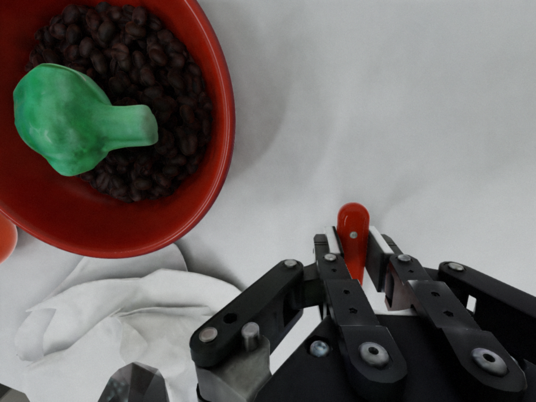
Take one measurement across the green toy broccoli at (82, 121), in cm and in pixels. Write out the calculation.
Actual span ≈ 5.0 cm
Edges: (57, 171), (100, 87)
Apparent span = √((100 − 57)² + (171 − 87)²) = 94 px
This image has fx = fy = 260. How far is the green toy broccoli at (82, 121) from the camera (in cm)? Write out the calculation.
Depth = focal length × actual span / apparent span = 260 × 5.0 / 94 = 13.8 cm
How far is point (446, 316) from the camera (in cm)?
7.7
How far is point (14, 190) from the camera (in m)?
0.160
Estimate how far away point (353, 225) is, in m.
0.142
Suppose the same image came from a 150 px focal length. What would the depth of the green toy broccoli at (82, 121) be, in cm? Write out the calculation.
Depth = focal length × actual span / apparent span = 150 × 5.0 / 94 = 8.0 cm
